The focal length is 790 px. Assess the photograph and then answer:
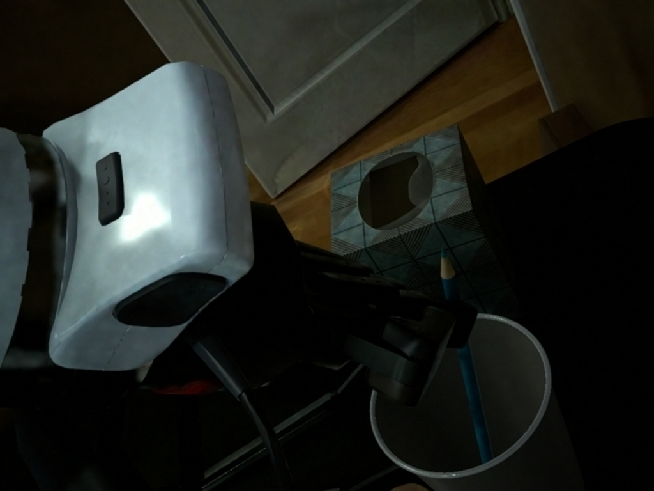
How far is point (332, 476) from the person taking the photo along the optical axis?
0.63 meters

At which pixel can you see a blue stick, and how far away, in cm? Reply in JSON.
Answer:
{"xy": [486, 452], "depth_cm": 44.2}

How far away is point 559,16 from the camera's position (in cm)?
109.0

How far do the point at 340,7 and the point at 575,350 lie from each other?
1.68m

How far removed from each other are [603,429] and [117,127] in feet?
1.43

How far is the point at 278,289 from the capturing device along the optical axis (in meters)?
0.28

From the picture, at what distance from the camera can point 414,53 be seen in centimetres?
225.8

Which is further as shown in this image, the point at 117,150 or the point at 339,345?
the point at 339,345

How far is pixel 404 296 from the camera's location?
343 millimetres

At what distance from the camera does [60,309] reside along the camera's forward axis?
0.22 metres

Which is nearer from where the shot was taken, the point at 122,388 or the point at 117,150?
the point at 117,150

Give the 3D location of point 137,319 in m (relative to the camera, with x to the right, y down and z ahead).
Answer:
(-0.053, 0.021, 0.221)

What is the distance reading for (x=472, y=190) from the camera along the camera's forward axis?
59.8 cm

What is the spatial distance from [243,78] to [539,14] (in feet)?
3.27

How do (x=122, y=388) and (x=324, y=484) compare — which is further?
(x=324, y=484)

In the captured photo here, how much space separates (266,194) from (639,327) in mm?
1805

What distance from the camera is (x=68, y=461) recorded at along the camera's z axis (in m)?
0.28

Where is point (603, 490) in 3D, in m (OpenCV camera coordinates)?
(0.181, 0.160, 0.519)
